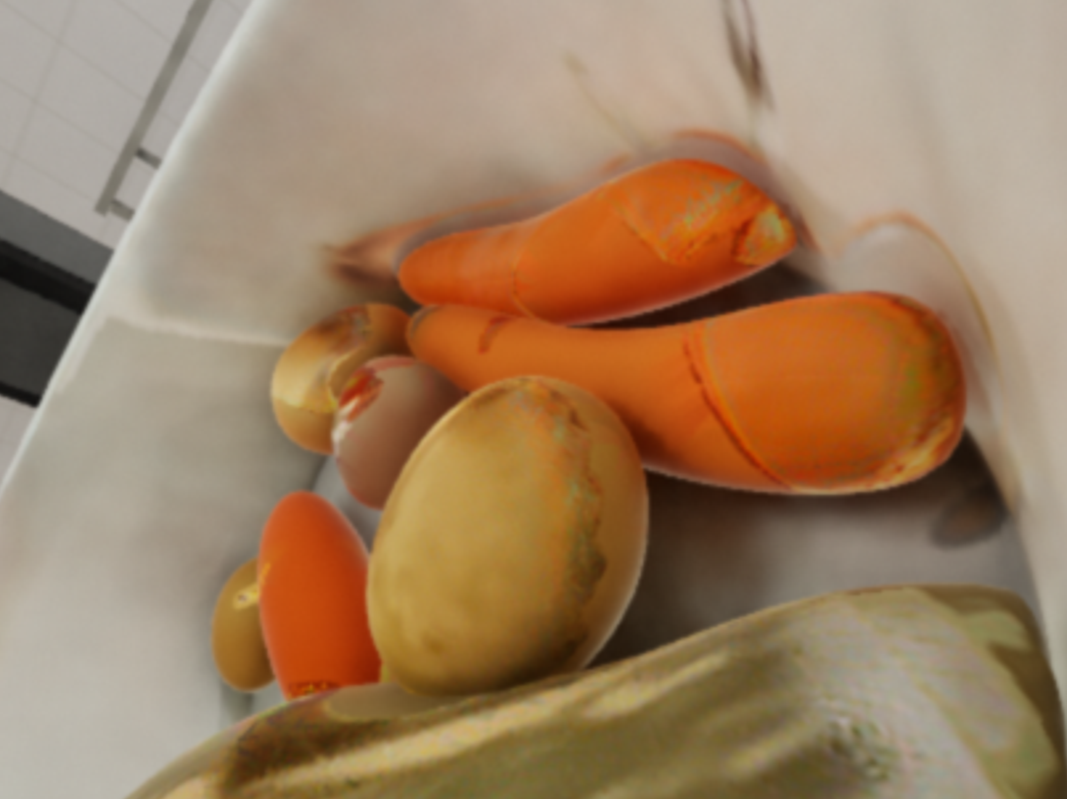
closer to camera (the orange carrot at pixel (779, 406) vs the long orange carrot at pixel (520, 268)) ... The orange carrot
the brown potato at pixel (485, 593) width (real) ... 4 centimeters
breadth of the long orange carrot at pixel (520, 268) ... 3 centimeters
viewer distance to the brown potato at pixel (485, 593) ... 7 centimeters
